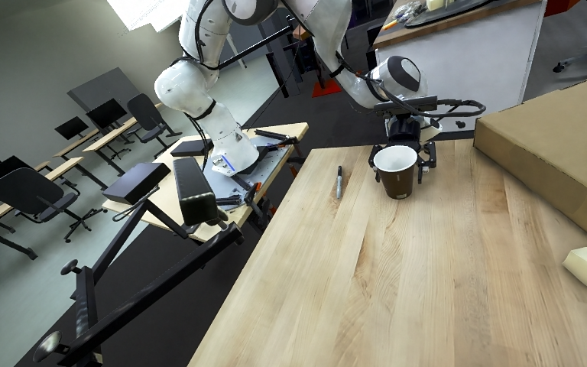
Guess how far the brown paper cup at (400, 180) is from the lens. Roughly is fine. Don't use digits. forty-nine centimetres
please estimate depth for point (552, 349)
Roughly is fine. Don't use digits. twenty-nine centimetres
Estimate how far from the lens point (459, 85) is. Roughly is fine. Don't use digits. one hundred forty-seven centimetres
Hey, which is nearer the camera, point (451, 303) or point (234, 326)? point (451, 303)
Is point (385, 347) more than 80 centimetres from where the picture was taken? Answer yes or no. no
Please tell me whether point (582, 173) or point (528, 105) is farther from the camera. point (528, 105)
